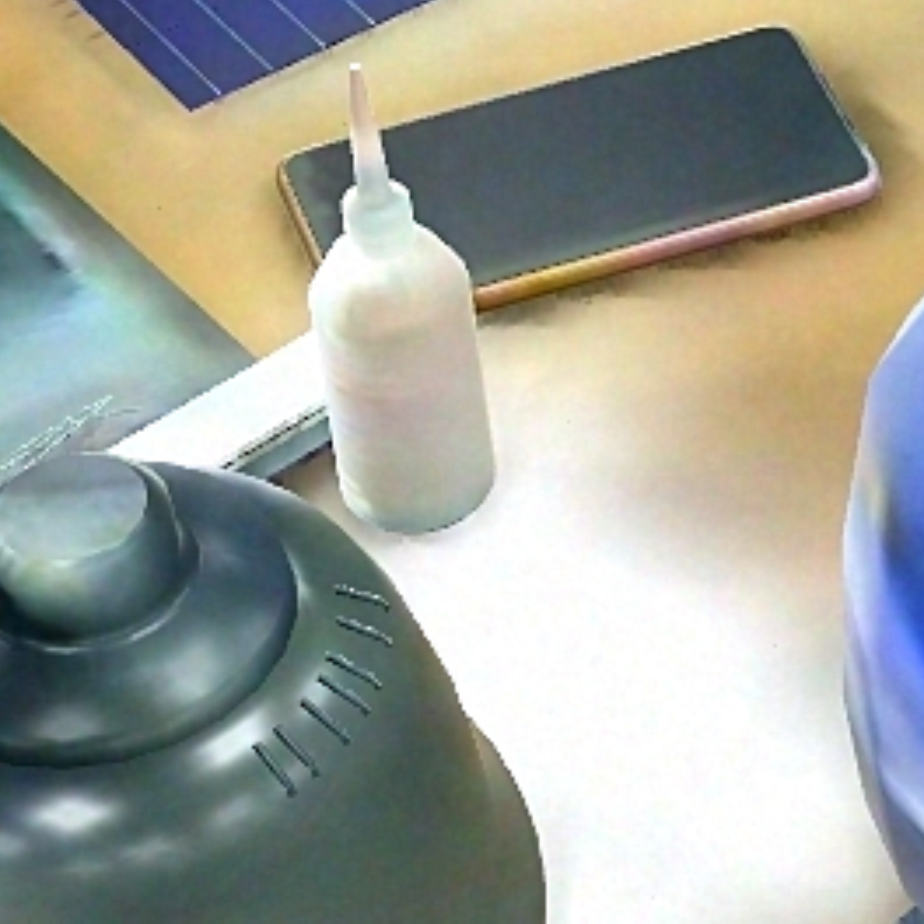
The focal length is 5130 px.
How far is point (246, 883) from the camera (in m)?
1.16
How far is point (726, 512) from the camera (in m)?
1.39
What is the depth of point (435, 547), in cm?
138.4
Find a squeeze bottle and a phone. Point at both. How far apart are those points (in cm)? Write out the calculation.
Squeeze bottle: pixel (411, 383), depth ≈ 135.1 cm
Phone: pixel (502, 187), depth ≈ 148.4 cm
Offset in the image plane ≈ 5.3 cm
Depth offset = 148.4 - 135.1 = 13.3 cm
Distance = sqrt(offset in the image plane^2 + depth offset^2) = sqrt(5.3^2 + 13.3^2) = 14.3 cm
